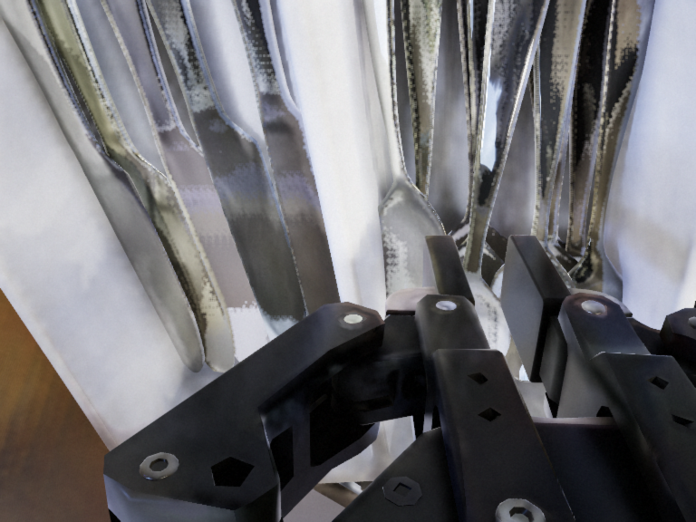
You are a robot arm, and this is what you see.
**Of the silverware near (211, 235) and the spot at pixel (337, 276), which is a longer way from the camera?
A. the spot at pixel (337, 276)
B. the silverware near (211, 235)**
B.

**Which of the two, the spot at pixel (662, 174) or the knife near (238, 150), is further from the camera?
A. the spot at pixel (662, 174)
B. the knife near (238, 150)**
B.

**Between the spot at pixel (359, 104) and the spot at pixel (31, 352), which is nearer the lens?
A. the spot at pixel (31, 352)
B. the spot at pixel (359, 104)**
B.

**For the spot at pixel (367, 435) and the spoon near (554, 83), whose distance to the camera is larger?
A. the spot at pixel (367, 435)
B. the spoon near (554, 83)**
B.

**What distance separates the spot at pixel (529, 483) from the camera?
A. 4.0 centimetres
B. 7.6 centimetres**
B.

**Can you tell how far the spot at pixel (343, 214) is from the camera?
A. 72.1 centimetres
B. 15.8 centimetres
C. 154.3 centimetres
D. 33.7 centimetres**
B.

